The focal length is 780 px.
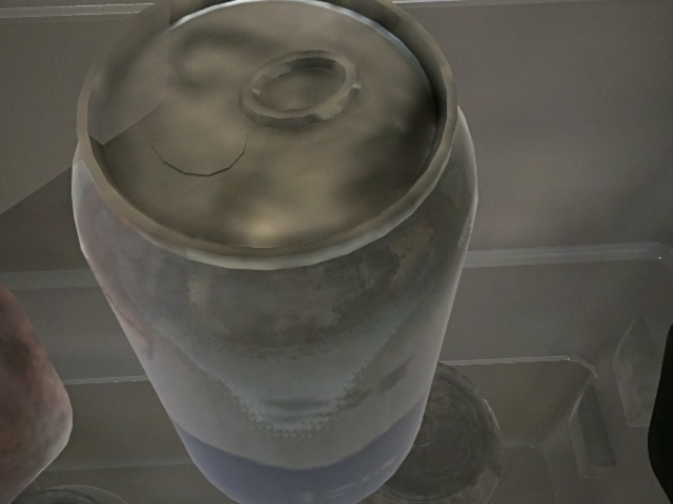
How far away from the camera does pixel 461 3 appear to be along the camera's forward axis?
16.2 centimetres

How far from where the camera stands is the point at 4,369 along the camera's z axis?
0.184 metres

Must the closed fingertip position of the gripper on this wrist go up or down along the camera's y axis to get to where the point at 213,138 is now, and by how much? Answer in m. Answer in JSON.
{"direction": "up", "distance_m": 0.028}

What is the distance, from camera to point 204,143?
110 mm

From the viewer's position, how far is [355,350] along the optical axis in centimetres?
11.5

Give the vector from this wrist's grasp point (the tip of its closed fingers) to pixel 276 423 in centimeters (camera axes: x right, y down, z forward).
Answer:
(-0.8, 1.8, 2.2)

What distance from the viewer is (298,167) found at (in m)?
0.108

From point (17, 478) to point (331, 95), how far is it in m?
0.133

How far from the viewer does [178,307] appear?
0.108 m

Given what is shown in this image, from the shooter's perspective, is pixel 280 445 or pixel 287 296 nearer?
pixel 287 296

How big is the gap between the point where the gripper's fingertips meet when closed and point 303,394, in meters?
0.016

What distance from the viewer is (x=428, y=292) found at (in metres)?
0.116

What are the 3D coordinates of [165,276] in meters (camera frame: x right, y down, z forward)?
(-0.023, 0.003, 0.107)

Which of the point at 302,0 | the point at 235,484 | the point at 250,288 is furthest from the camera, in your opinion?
the point at 235,484

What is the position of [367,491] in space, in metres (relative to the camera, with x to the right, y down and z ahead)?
(0.008, 0.058, 0.190)

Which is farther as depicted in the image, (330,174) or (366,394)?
(366,394)

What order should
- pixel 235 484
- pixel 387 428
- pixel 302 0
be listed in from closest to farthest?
pixel 302 0 < pixel 387 428 < pixel 235 484

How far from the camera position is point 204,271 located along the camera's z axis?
104 mm

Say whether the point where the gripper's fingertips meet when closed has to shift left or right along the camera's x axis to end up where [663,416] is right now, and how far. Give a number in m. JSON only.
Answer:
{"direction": "right", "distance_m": 0.043}

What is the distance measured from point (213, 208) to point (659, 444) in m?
0.065

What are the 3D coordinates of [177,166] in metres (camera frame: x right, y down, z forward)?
(-0.022, -0.012, 0.108)

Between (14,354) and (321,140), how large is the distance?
0.114 m

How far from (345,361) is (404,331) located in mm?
10

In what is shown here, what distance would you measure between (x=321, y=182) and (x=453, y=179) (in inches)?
0.81

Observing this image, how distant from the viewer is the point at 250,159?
0.358 feet

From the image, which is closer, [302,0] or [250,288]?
[250,288]

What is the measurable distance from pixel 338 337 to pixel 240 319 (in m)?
0.014
